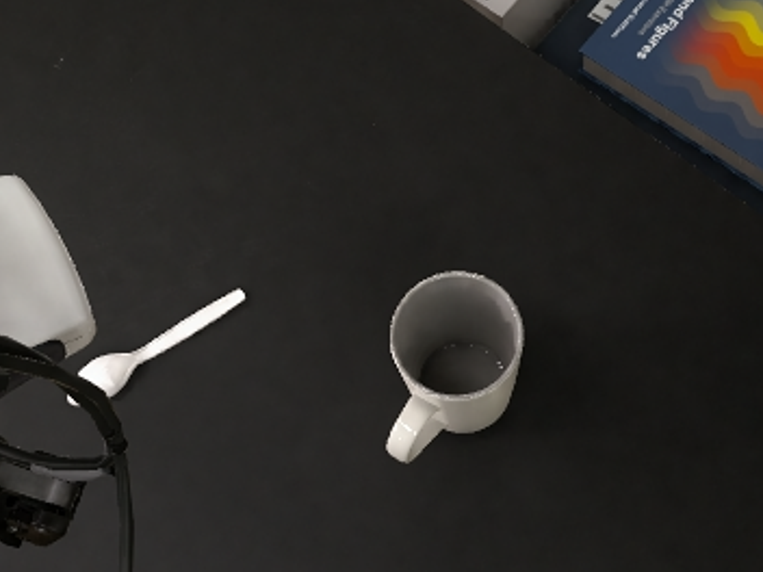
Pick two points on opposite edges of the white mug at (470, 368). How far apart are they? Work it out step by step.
Real size ≈ 7.6 cm
Endpoints: (396, 365), (517, 370)
Size in pixels = sqrt((517 - 396)^2 + (370 - 365)^2) = 121 px
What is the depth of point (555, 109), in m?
1.134
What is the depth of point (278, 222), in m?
1.106
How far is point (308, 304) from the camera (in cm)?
107.7
